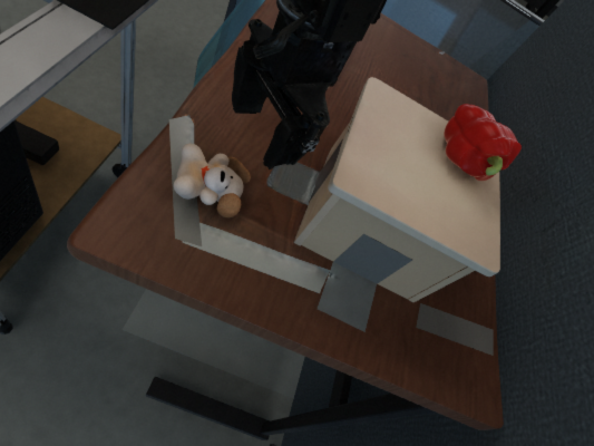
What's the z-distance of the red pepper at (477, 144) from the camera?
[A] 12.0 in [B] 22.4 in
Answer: A
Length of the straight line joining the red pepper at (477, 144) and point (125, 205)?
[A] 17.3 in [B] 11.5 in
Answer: B
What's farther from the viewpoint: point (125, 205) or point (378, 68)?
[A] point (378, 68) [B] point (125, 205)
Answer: A
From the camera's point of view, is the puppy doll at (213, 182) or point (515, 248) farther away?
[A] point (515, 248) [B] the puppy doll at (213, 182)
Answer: A
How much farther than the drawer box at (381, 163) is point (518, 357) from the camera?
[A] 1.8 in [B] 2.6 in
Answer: B
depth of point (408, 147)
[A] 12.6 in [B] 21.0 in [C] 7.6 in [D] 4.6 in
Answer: A
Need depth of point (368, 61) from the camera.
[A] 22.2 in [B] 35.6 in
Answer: A
